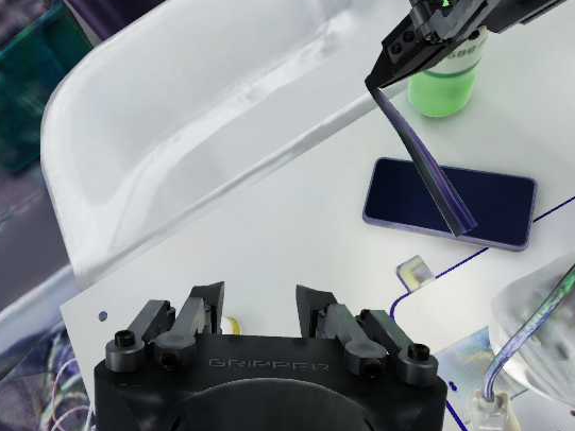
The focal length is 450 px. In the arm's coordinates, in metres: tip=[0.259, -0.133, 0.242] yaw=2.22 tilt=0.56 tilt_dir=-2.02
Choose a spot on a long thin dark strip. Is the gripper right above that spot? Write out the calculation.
Long thin dark strip: pixel (461, 220)
Spot straight below the gripper: (322, 336)
Offset right in the image ≈ 0.107 m
Offset up in the image ≈ 0.045 m
Image right, in the arm's axes = (cos(yaw), sin(yaw)) = (cos(2.22), sin(2.22)) = (-0.605, 0.797)
Image up, in the arm's axes = (-sin(yaw), cos(yaw)) = (-0.797, -0.605)
Move = offset right × image right + offset up × image up = 0.107 × (-0.605, 0.797) + 0.045 × (-0.797, -0.605) = (-0.101, 0.058) m
New position = tip + move = (0.259, -0.133) + (-0.101, 0.058) = (0.158, -0.075) m
Length of the move = √((-0.101)² + 0.058²) = 0.116 m
Lined up (within 0.02 m)? 0.116 ≥ 0.02, so no
